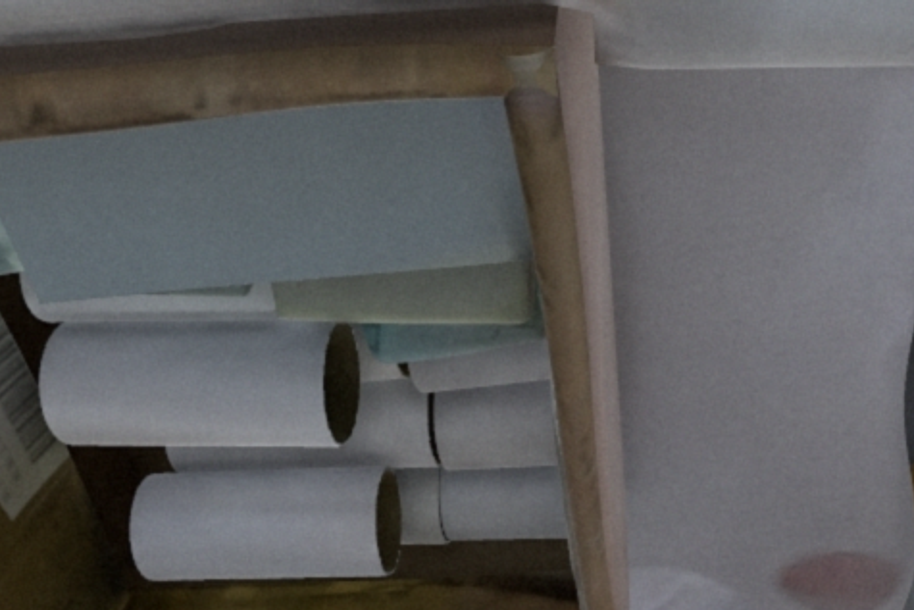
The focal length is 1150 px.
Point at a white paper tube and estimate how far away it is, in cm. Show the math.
Position in the image: (243, 512)
Endpoints: (129, 526), (401, 520)
Span in pixels = √((401 − 129)² + (526 − 520)²) = 272 px
Real span ≈ 10.9 cm
Distance from the camera = focal length × real span ÷ span in pixels = 1150 × 10.9 ÷ 272 = 46.1 cm
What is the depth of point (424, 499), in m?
0.483
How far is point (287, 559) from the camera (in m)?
0.450
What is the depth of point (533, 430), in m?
0.451
